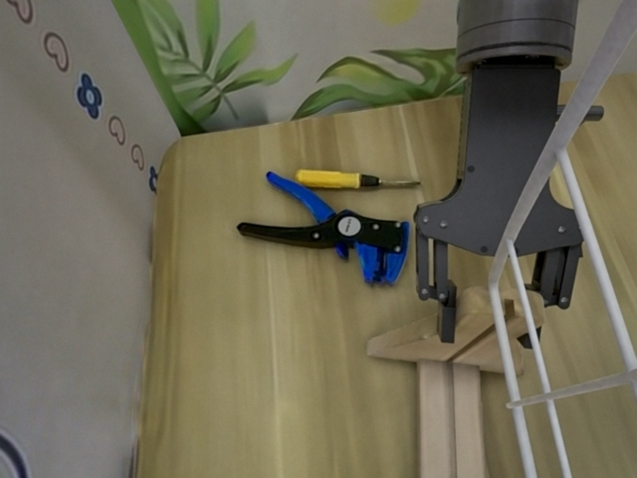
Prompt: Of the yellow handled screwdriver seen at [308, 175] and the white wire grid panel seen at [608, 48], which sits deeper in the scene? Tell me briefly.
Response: The yellow handled screwdriver lies farther out.

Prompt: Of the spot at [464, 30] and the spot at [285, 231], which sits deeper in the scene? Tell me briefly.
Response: The spot at [285, 231] lies farther out.

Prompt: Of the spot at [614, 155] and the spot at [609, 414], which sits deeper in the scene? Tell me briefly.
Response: The spot at [614, 155] lies farther out.

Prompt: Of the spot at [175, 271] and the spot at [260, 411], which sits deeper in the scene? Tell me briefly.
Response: The spot at [175, 271] lies farther out.

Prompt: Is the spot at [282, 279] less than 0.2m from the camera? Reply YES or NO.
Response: NO

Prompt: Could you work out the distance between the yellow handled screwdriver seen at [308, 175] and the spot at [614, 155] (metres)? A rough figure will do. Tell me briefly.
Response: Best guess: 0.32m.

